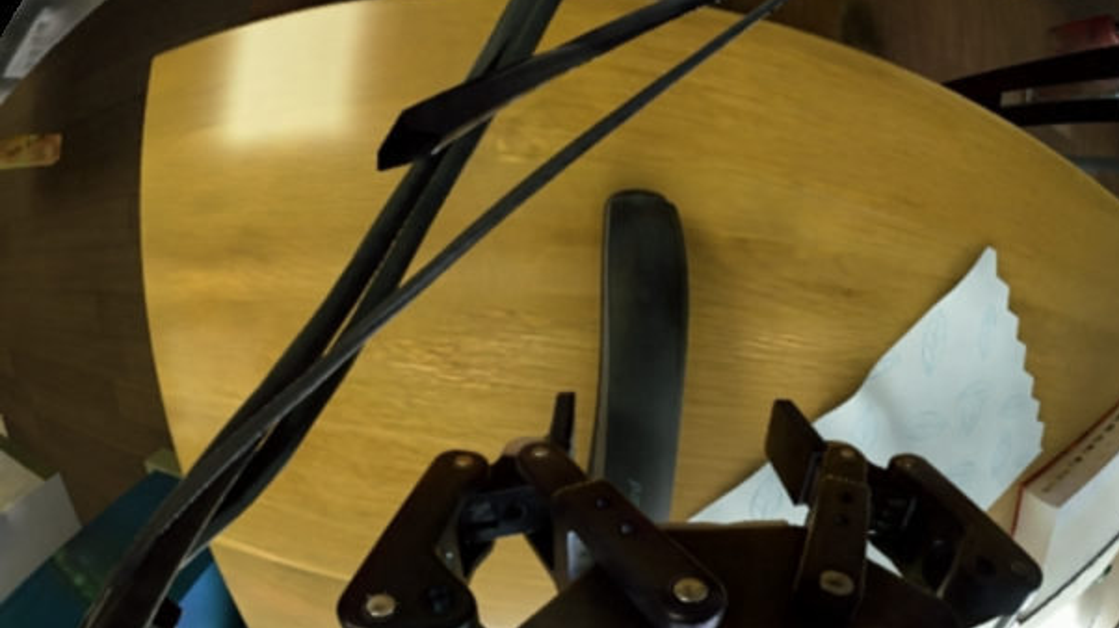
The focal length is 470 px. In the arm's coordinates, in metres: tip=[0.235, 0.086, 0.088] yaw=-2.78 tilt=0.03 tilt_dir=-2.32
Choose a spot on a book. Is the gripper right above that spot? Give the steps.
Book: pixel (1073, 530)
Going straight down, the gripper lands at: (663, 389)
Offset right in the picture ≈ 0.367 m
Offset up in the picture ≈ -0.117 m
Picture right, in the arm's axes = (cos(yaw), sin(yaw)) = (cos(-2.78), sin(-2.78)) = (-0.935, -0.354)
Picture up, in the arm's axes = (-sin(yaw), cos(yaw)) = (0.354, -0.935)
Move = offset right × picture right + offset up × picture up = 0.367 × (-0.935, -0.354) + (-0.117) × (0.354, -0.935) = (-0.385, -0.021) m
Target = tip + move = (0.235, 0.086) + (-0.385, -0.021) = (-0.150, 0.065) m
Length of the move = √((-0.385)² + (-0.021)²) = 0.386 m
Lined up (within 0.02 m)? 0.386 ≥ 0.02, so no
